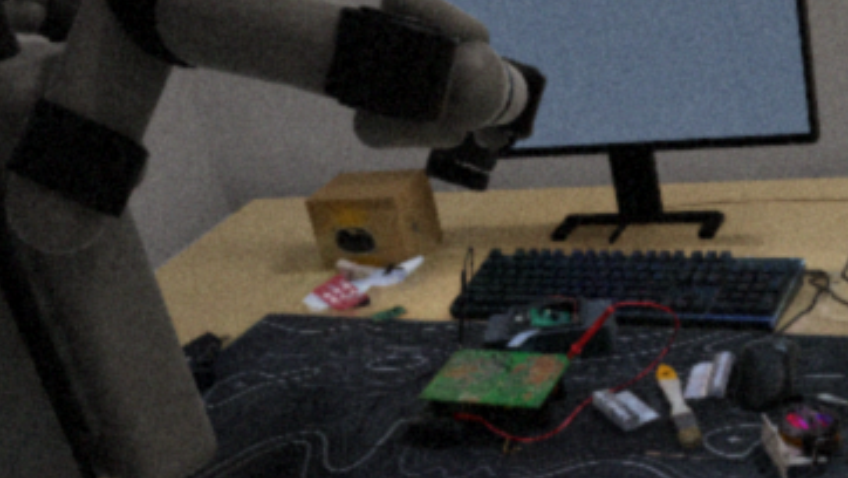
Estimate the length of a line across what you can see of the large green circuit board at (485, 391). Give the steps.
Physical span ≈ 15.6 cm
Edge pixels: (426, 388), (566, 396)
Apparent span = √((566 - 426)² + (396 - 388)²) = 140 px
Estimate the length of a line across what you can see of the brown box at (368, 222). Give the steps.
Physical span ≈ 18.4 cm
Edge pixels: (314, 236), (435, 205)
Apparent span = √((435 - 314)² + (236 - 205)²) = 125 px
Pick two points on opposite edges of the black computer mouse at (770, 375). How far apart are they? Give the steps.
Physical span ≈ 6.0 cm
Edge pixels: (737, 370), (793, 379)
Apparent span = √((793 - 737)² + (379 - 370)²) = 57 px
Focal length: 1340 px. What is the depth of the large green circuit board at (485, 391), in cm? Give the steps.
Depth = focal length × physical span / apparent span = 1340 × 15.6 / 140 = 149.3 cm
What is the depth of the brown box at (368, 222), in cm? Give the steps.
Depth = focal length × physical span / apparent span = 1340 × 18.4 / 125 = 197.2 cm
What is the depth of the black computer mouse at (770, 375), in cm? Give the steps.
Depth = focal length × physical span / apparent span = 1340 × 6.0 / 57 = 141.1 cm
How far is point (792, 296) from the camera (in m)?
1.587
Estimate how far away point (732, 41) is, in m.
1.641
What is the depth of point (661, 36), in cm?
167.5
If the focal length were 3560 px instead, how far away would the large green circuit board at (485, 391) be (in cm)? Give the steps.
Depth = focal length × physical span / apparent span = 3560 × 15.6 / 140 = 396.7 cm
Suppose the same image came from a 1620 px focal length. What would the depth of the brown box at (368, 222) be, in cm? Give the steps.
Depth = focal length × physical span / apparent span = 1620 × 18.4 / 125 = 238.5 cm
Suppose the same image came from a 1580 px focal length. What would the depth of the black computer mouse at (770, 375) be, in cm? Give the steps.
Depth = focal length × physical span / apparent span = 1580 × 6.0 / 57 = 166.3 cm
